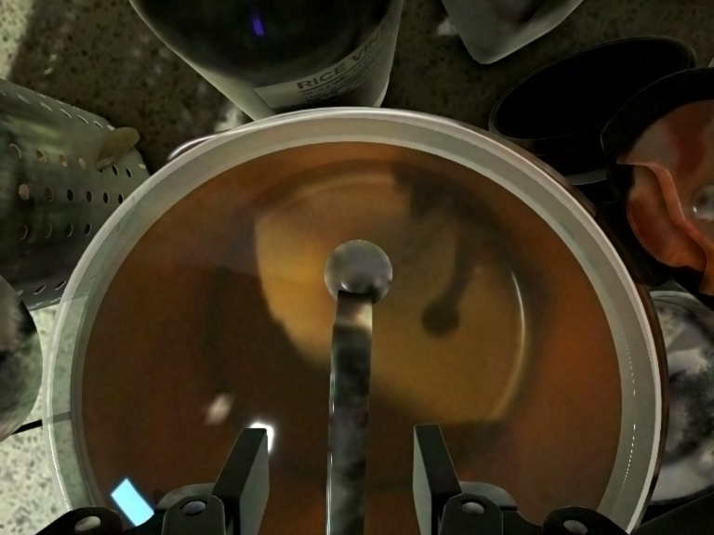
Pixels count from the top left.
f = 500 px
How much is the distance from the wooden utensil at pixel 116,137 to pixel 661,22 (millimeters)? Answer in JSON.
Answer: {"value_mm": 324}
I'd like the distance from the camera to the wooden utensil at pixel 116,137. Give it in millimeters. Answer in JSON.
Answer: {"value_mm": 276}
how much farther is pixel 661,22 compared to pixel 343,263
Give it in millimeters. Answer in JSON.
Answer: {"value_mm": 144}
